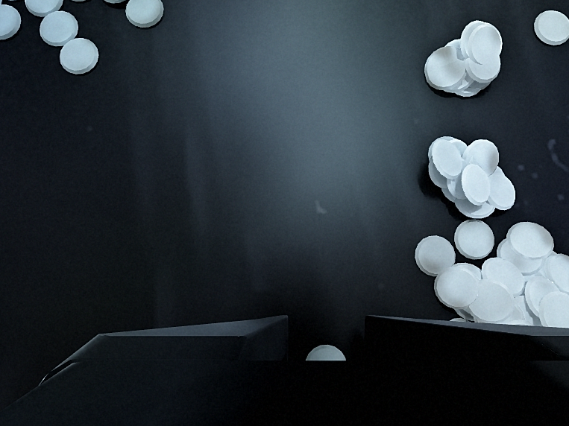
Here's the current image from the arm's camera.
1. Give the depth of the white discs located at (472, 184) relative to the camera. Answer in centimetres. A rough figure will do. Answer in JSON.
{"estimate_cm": 12}
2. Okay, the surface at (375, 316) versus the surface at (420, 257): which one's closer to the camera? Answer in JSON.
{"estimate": "surface at (375, 316)"}
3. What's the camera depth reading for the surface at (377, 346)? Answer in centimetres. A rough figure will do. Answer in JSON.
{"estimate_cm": 9}
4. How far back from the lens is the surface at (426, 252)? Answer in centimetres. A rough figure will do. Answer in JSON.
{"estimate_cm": 12}
